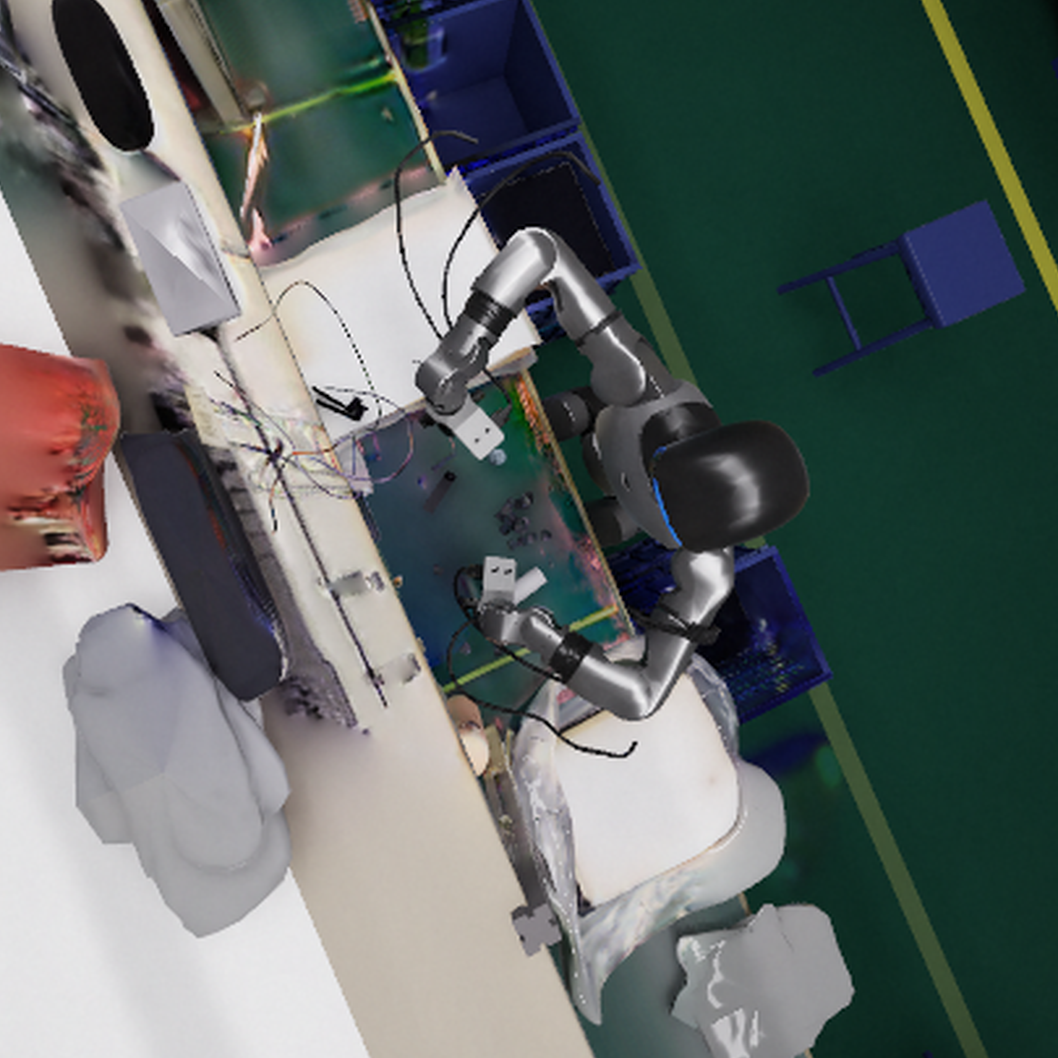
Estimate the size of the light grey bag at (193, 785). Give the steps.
Physical size ≈ 27.4 cm
Opposite edges: (76, 647), (279, 887)
Apparent size = sqrt((279 - 76)^2 + (887 - 647)^2) = 314 px
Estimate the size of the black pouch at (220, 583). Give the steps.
Physical size ≈ 25.2 cm
Opposite edges: (154, 433), (268, 692)
Apparent size = sqrt((268 - 154)^2 + (692 - 433)^2) = 283 px
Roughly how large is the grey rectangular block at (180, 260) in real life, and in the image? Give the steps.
Physical size ≈ 14.7 cm
Opposite edges: (151, 190), (208, 328)
Apparent size = sqrt((208 - 151)^2 + (328 - 190)^2) = 149 px
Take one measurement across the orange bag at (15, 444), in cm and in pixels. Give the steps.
Physical size ≈ 18.7 cm
Opposite edges: (11, 569), (19, 347)
Apparent size = sqrt((19 - 11)^2 + (569 - 347)^2) = 222 px
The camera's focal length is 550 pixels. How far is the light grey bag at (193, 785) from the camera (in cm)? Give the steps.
Distance = focal length * physical size / apparent size = 550 * 27.4 / 314 = 48.0 cm
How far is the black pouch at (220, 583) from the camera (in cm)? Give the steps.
Distance = focal length * physical size / apparent size = 550 * 25.2 / 283 = 49.0 cm
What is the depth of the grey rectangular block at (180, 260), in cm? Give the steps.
Distance = focal length * physical size / apparent size = 550 * 14.7 / 149 = 54.3 cm
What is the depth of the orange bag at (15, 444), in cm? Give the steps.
Distance = focal length * physical size / apparent size = 550 * 18.7 / 222 = 46.3 cm
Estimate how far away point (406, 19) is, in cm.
130.8
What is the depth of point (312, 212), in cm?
97.8
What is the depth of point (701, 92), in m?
1.882
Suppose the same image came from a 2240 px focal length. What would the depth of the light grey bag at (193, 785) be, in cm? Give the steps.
Distance = focal length * physical size / apparent size = 2240 * 27.4 / 314 = 195.5 cm
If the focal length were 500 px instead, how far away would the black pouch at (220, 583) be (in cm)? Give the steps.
Distance = focal length * physical size / apparent size = 500 * 25.2 / 283 = 44.5 cm
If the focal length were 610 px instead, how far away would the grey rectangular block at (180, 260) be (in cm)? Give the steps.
Distance = focal length * physical size / apparent size = 610 * 14.7 / 149 = 60.2 cm
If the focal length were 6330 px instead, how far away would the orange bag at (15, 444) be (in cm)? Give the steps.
Distance = focal length * physical size / apparent size = 6330 * 18.7 / 222 = 533.2 cm
